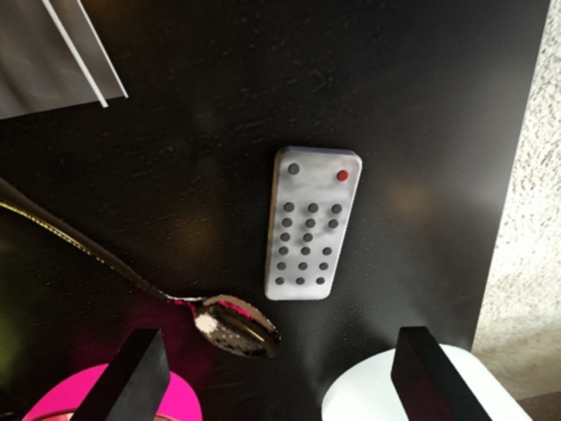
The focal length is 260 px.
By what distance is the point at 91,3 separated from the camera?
0.312ft

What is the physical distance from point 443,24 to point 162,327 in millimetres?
236

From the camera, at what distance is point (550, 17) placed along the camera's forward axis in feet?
1.552

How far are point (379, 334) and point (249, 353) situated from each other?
4.28 inches

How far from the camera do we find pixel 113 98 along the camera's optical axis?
11.1cm

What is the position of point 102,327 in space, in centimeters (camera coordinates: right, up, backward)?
(-12.3, -8.1, -17.6)

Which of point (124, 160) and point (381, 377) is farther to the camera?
point (381, 377)

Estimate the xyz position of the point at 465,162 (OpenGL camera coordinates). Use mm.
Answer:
(104, 27, -144)

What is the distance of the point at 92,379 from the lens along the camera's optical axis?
0.165m

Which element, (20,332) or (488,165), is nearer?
(488,165)

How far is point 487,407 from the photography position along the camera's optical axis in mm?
177

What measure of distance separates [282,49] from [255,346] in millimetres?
186

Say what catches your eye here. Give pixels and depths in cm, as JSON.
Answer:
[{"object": "spoon", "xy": [221, 322], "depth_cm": 18.1}, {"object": "white remote", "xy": [323, 173], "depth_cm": 12.7}]

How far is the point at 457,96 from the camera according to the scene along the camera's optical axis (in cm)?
12.6

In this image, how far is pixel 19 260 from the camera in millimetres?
144

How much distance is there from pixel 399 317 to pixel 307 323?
76mm

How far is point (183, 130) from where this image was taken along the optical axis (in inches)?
4.72

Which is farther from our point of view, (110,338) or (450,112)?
(110,338)
